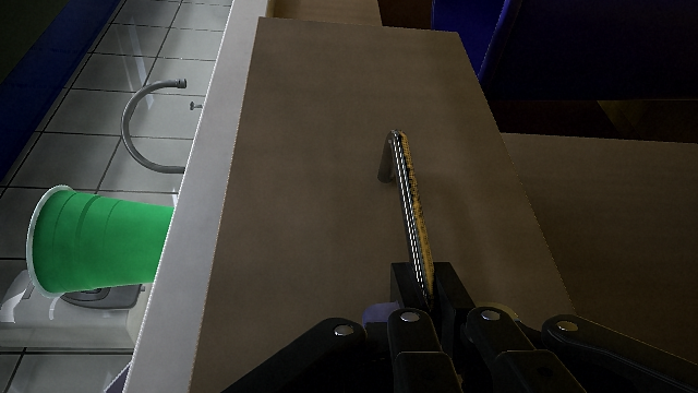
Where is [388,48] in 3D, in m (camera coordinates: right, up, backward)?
(0.028, 0.106, -0.328)

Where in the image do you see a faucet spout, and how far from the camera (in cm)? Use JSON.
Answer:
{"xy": [127, 140], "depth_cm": 105.4}

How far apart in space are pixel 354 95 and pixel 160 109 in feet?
3.933

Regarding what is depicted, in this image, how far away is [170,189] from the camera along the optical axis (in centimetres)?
112.9

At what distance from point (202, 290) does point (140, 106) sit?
124.2cm

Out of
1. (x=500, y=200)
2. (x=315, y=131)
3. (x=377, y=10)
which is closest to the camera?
(x=500, y=200)

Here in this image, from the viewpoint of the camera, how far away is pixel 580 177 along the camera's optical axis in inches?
15.81

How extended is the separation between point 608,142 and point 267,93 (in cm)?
34.0

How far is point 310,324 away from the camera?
17.7cm

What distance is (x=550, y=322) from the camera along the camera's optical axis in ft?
0.388

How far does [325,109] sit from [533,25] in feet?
1.807

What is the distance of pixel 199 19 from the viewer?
1715 millimetres

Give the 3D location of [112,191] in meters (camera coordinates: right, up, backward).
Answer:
(-0.569, 0.012, -1.107)

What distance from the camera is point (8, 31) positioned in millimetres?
1092

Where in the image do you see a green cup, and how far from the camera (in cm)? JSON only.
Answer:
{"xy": [88, 250], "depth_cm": 34.9}

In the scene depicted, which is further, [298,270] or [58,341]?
[58,341]

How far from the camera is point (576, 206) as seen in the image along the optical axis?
37.6cm

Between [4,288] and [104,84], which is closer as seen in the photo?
[4,288]

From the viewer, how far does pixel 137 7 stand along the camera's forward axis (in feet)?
5.667
